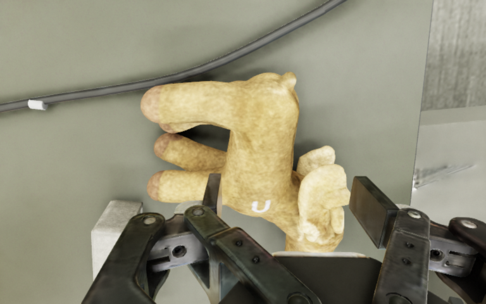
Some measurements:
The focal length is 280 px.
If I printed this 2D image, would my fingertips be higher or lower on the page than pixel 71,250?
Higher.
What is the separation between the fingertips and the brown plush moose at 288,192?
5.2 centimetres.
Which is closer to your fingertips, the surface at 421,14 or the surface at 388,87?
The surface at 388,87.
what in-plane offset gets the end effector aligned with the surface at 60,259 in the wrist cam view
Left: 21.1 centimetres and down: 12.8 centimetres.
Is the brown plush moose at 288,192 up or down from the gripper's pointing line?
Down.
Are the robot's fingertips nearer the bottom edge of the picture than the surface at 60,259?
No.
